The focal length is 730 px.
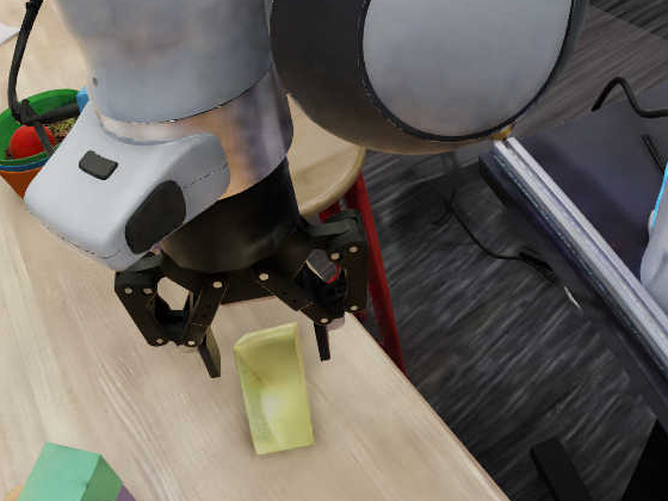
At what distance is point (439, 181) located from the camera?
2.089 meters

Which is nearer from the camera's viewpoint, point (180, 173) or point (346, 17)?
point (346, 17)

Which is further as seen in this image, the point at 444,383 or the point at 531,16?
the point at 444,383

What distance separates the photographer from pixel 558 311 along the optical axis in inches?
67.02

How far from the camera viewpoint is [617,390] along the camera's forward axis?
1526 millimetres

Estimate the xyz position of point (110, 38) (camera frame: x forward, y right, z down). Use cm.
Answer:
(25.7, -8.3, -7.9)

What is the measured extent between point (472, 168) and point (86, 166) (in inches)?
74.44

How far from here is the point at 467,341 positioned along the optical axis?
1692mm

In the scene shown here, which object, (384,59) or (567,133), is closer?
(384,59)

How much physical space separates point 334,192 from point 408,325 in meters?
0.734

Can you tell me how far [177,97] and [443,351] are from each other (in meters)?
1.474

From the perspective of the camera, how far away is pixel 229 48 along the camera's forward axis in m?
0.278

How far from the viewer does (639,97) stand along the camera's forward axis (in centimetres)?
81.5

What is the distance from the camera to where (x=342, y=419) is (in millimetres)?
472

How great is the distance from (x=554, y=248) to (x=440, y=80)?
1.726ft

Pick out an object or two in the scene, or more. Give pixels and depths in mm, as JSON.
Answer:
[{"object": "yellow triangular block", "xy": [283, 430], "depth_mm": 460}, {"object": "small green block", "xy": [78, 483], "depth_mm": 375}]

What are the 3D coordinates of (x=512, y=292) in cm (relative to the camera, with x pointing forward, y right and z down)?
(176.8, 43.9, 10.9)

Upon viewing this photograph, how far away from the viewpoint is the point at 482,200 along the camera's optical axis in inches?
78.99
